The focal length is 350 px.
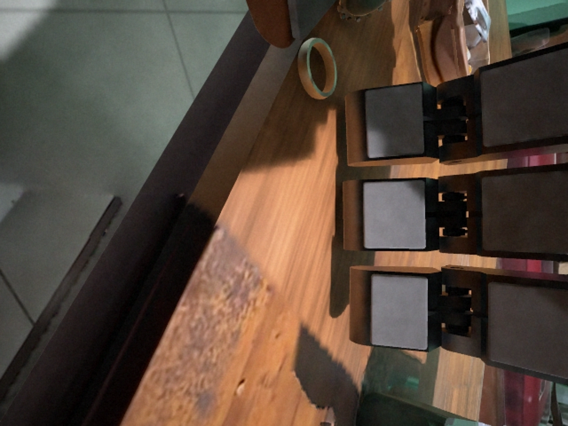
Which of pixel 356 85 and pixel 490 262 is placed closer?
pixel 356 85

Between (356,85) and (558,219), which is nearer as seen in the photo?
(558,219)

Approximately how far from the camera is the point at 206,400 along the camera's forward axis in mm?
98

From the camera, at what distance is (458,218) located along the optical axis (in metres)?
0.138

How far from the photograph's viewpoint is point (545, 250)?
0.112 m

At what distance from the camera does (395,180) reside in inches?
5.42

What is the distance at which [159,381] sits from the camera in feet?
0.282

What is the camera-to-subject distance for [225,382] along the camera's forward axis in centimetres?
10.3

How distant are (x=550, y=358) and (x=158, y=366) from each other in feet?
0.373

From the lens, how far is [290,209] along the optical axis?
126 millimetres

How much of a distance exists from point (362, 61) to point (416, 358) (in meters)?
0.194

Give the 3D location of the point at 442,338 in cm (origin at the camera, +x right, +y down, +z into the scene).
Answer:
(6.2, 4.9, 13.7)

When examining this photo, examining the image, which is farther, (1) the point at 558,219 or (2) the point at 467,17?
(2) the point at 467,17

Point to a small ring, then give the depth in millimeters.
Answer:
(311, 86), 127 millimeters

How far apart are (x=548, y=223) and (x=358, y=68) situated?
101 mm

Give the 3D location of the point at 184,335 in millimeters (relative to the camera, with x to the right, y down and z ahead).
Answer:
(-26, 32, 91)

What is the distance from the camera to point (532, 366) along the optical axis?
4.32 inches

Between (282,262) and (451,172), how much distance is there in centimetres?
23.7
